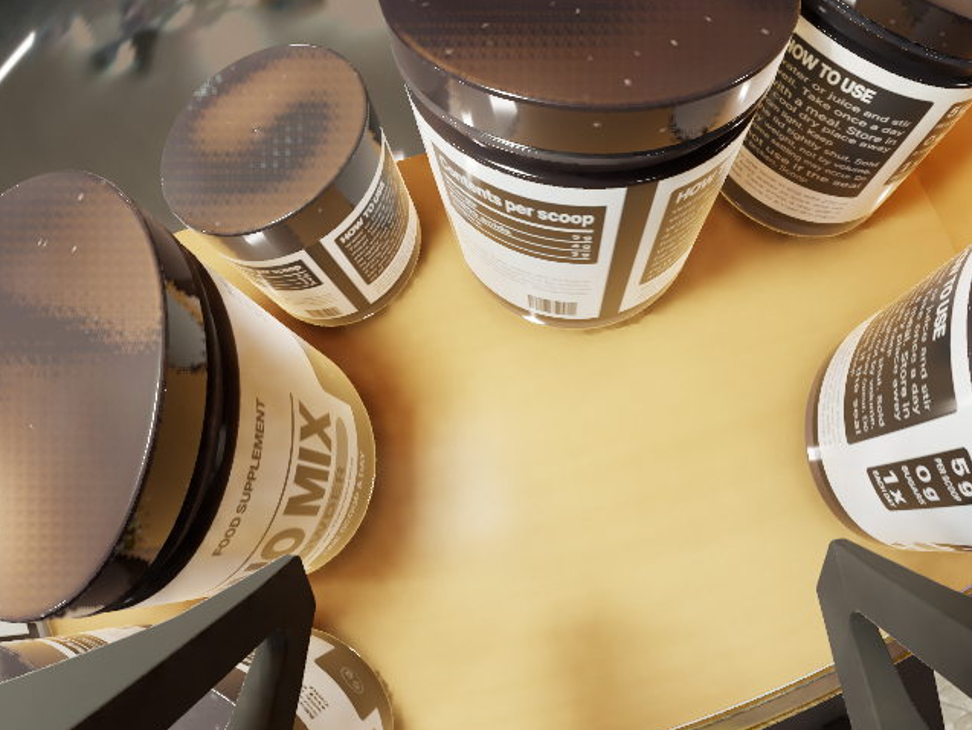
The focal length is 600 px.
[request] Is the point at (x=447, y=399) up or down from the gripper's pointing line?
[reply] down
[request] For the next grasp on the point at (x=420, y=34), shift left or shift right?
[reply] left
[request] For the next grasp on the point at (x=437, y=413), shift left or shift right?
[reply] left
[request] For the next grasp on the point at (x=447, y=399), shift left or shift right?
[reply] left
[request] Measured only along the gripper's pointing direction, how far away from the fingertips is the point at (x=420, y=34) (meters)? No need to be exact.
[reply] 0.07 m
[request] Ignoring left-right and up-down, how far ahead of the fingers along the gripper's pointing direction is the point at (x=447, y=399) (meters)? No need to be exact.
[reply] 0.18 m
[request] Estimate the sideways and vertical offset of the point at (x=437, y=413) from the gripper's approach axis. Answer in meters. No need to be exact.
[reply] 0.06 m left, 0.06 m down
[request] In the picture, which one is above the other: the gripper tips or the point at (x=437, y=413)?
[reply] the point at (x=437, y=413)
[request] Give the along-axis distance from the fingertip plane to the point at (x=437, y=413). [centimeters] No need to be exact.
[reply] 17 cm
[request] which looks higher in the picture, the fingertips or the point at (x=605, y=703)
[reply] the fingertips
